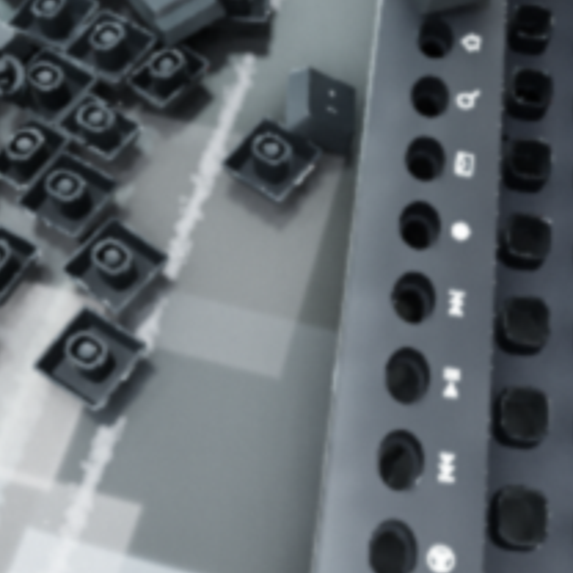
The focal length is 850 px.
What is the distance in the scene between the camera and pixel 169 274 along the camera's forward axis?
195 millimetres

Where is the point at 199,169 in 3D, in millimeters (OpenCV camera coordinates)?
(-21, -28, 208)

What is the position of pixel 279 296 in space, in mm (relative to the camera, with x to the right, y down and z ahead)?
(-1, 2, 192)

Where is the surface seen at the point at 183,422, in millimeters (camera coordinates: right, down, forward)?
(-22, 29, 179)

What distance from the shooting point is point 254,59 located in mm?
223

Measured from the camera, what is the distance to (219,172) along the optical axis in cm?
20.7

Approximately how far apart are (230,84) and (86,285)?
6.6 centimetres

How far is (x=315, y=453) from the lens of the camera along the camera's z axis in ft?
0.577

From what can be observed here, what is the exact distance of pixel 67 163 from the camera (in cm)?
20.4

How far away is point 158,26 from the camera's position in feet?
0.704

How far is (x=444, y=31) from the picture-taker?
19.8 cm

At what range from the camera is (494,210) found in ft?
0.574

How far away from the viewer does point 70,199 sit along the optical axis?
19.2 centimetres
